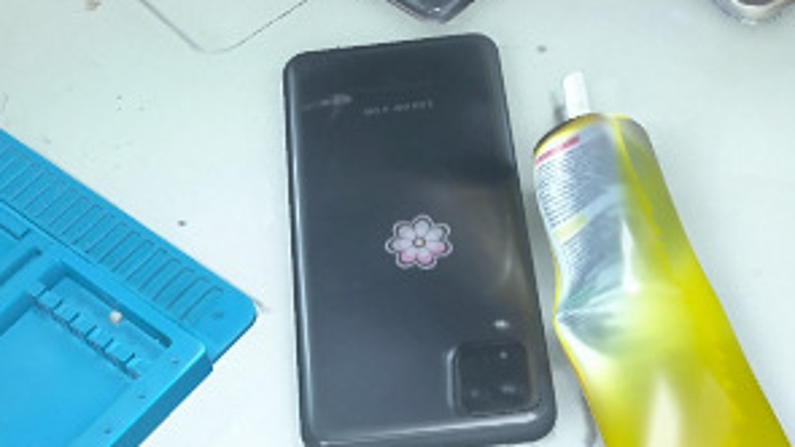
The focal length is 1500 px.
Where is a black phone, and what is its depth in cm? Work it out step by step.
Location: (384, 146)
Edge pixels: (291, 258), (527, 235)
Span in the image = sqrt((527 - 291)^2 + (258 - 235)^2) = 237 px
Actual span ≈ 7.6 cm
Depth = focal length * actual span / span in the image = 1500 * 7.6 / 237 = 48.1 cm
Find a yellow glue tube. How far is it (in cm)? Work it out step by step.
Location: (696, 391)
Edge pixels: (593, 412), (738, 344)
Span in the image = sqrt((738 - 593)^2 + (412 - 344)^2) = 160 px
Actual span ≈ 4.7 cm
Depth = focal length * actual span / span in the image = 1500 * 4.7 / 160 = 44.1 cm
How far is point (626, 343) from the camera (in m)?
0.431
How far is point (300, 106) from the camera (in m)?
0.517
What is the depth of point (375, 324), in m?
0.461
